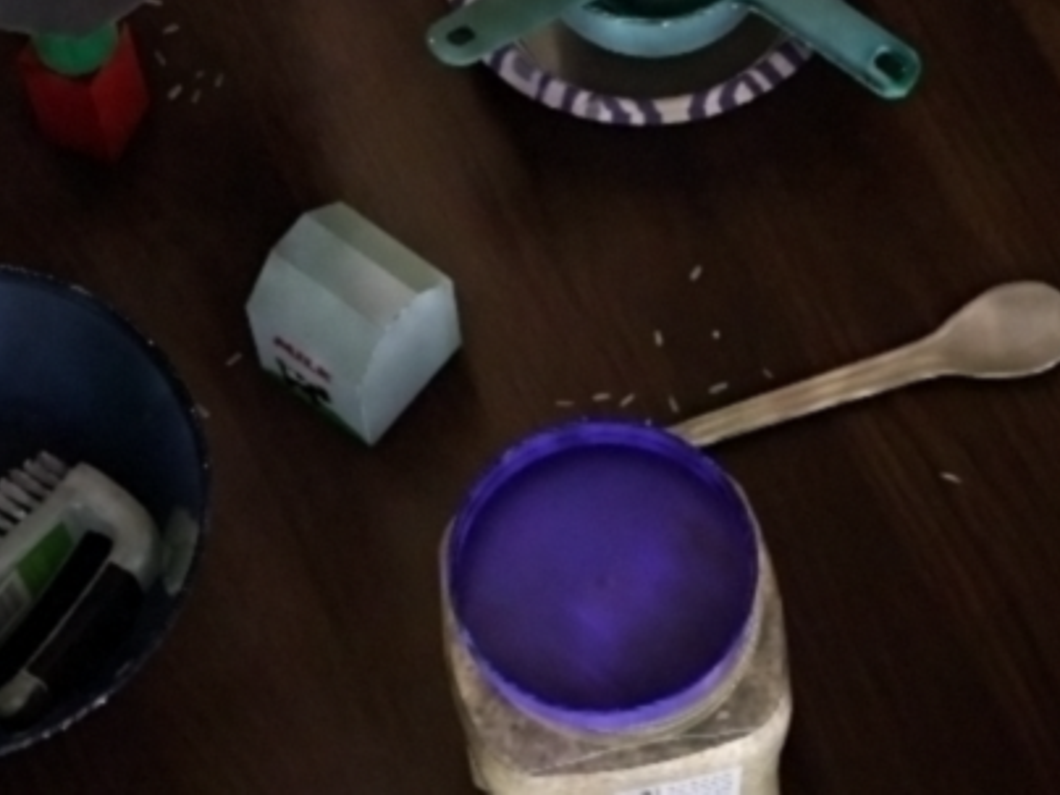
Operator: For a two-finger grasp, how wide is the purple lid @ 628,518?
(A) 0.05 metres
(B) 0.09 metres
(C) 0.17 metres
Robot: (B)
Operator: If I'm looking through this camera, how far away is the dish brush?
(A) 0.56 metres
(B) 1.22 metres
(C) 5.76 metres
(D) 2.65 metres
Robot: (B)
Operator: Identify the one closer to the camera: the wooden spoon or the purple lid @ 628,518.
(A) the wooden spoon
(B) the purple lid
Robot: (B)
Operator: Q: distance between the dish brush @ 87,499 and the purple lid @ 628,518?
(A) 0.23 metres
(B) 0.82 metres
(C) 0.12 metres
(D) 0.43 metres
Robot: (A)
